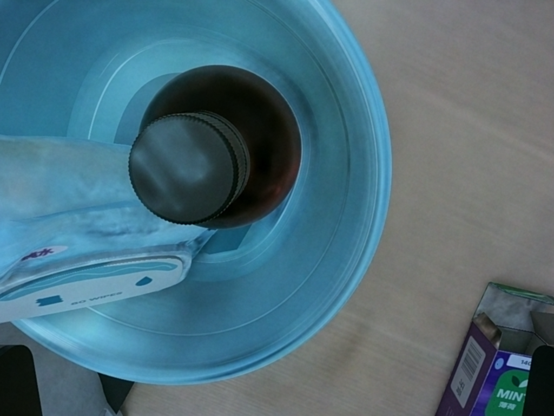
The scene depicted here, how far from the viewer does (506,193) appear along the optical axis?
28.7 cm

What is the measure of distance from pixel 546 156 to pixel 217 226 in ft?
0.89

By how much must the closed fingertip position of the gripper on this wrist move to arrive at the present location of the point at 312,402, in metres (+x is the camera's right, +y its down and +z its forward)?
(0.033, 0.154, 0.277)

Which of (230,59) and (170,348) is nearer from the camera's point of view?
(170,348)

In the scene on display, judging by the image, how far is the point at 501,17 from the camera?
0.839ft

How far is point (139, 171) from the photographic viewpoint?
9.7cm

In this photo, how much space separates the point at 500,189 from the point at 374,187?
0.511 feet

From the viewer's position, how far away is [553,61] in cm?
26.2

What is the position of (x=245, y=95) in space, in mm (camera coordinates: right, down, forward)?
(-10, -38, 122)

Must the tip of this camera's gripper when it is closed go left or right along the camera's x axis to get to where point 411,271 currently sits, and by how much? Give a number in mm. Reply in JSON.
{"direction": "right", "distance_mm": 113}

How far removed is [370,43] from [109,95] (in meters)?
0.20

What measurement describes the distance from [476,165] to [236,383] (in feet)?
0.93

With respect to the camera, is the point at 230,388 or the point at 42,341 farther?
the point at 230,388

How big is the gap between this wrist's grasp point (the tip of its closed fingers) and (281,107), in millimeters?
92

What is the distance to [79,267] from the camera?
0.18m

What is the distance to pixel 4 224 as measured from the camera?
5.71 inches

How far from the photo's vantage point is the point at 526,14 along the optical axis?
255 millimetres

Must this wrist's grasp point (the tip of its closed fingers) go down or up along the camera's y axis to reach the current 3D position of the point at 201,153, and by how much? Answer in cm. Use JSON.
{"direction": "up", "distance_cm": 4.5}

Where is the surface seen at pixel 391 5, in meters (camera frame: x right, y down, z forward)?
(0.081, -0.142, 0.257)

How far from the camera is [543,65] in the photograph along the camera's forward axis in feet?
0.86

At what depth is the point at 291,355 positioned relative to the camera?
1.094ft

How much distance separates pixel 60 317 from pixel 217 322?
0.332 ft

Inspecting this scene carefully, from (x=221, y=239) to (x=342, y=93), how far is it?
0.528ft

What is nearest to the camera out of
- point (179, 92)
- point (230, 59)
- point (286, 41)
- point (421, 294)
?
point (179, 92)

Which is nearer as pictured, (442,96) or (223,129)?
(223,129)

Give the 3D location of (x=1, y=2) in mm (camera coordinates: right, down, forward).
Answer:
(-139, -104, 184)

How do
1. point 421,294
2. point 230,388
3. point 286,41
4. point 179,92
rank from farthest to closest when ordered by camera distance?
point 230,388 > point 421,294 > point 286,41 > point 179,92
